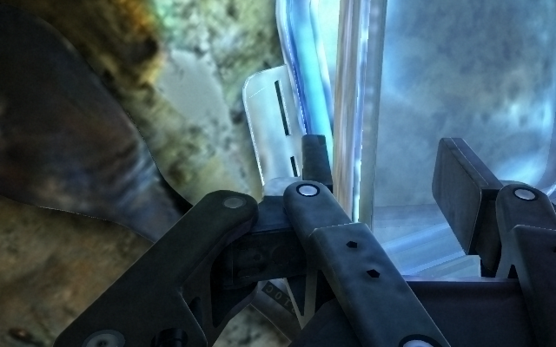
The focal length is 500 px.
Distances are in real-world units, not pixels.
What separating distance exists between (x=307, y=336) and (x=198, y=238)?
31 millimetres

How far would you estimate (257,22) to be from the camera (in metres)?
0.219

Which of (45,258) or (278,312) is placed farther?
(278,312)

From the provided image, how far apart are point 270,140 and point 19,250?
11.7 cm

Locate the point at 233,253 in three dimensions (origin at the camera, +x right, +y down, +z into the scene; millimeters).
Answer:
(-10, 19, 116)

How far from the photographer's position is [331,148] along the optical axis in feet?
0.767

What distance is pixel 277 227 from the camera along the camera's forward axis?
118 millimetres

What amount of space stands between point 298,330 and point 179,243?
0.158m

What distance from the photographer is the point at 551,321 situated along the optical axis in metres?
0.078

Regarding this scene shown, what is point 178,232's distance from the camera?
104 mm

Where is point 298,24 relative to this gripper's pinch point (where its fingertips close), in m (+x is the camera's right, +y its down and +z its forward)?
(-0.025, -0.060, 0.047)

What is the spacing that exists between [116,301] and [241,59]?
154 mm

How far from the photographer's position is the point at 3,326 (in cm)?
21.8

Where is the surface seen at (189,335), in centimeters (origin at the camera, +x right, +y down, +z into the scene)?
(-1.4, 2.6, 7.9)

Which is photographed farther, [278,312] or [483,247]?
[278,312]

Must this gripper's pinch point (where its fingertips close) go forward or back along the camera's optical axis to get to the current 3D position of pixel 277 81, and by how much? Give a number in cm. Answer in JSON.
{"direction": "forward", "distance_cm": 5.9}

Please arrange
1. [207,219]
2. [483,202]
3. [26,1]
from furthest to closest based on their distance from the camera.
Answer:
[26,1]
[483,202]
[207,219]

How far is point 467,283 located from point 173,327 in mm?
56

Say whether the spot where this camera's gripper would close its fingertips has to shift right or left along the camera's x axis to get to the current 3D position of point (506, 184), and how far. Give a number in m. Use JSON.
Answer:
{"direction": "right", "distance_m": 0.029}

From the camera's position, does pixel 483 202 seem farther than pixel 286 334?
No

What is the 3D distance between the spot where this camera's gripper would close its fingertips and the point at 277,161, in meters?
0.064

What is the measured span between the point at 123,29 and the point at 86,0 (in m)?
0.017

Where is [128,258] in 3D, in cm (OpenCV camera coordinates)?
(-6.8, 3.9, 22.7)

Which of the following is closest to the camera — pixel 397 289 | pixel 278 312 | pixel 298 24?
pixel 397 289

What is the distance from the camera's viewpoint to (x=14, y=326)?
0.219 meters

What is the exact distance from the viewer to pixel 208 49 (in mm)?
216

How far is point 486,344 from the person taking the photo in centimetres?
8.2
